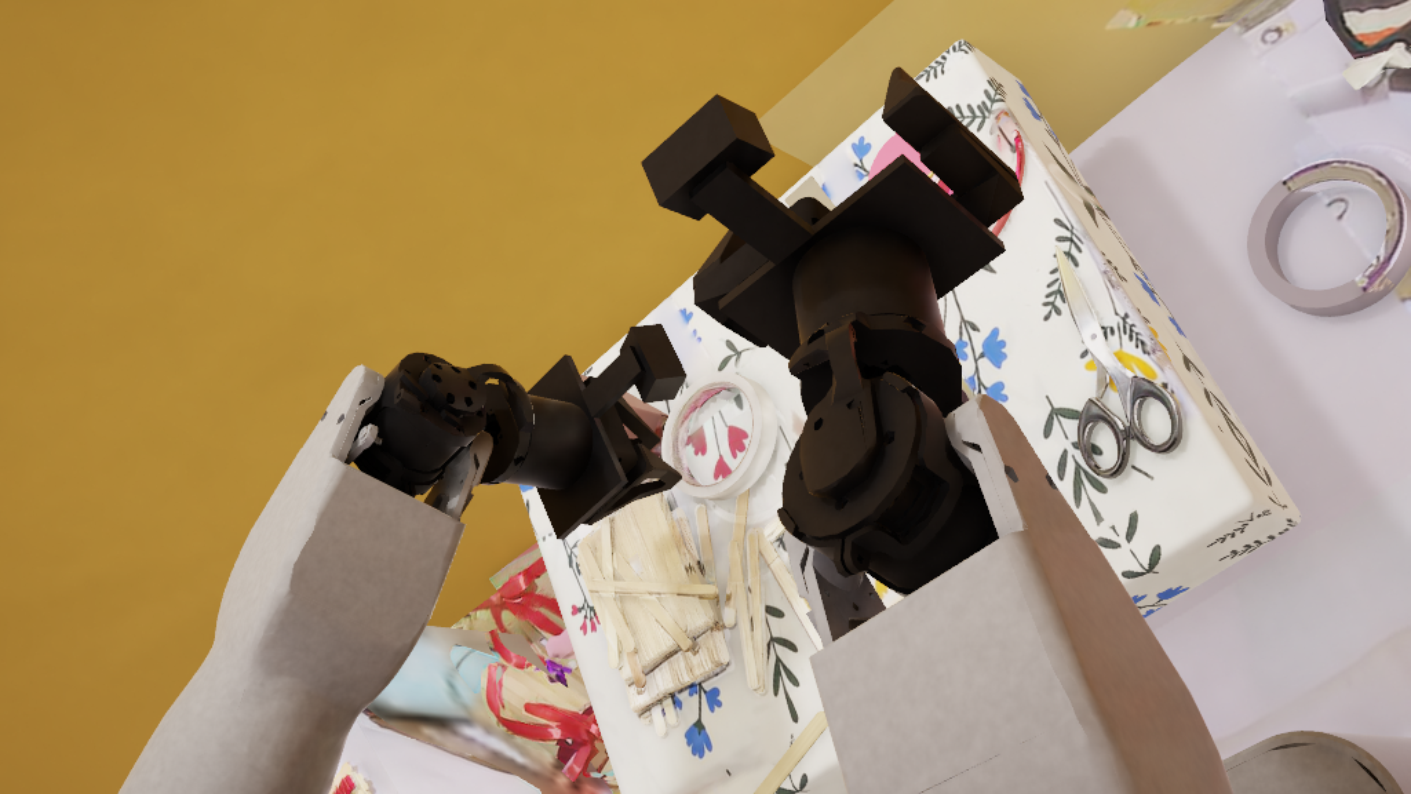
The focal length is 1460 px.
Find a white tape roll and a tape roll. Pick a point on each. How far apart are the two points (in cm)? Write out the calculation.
White tape roll: pixel (680, 416), depth ≈ 111.8 cm
Tape roll: pixel (1392, 269), depth ≈ 99.5 cm
Gap across the image ≈ 50.0 cm
Depth gap = 111.8 - 99.5 = 12.3 cm
Total distance = √(gap across the image² + depth gap²) = √(50.0² + 12.3²) = 51.5 cm
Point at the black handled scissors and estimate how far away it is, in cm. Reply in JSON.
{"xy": [1097, 414], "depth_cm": 90.2}
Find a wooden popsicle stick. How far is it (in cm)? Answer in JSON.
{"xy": [780, 774], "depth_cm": 101.0}
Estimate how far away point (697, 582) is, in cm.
106.9
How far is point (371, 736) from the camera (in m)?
1.217
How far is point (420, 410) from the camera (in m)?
0.822
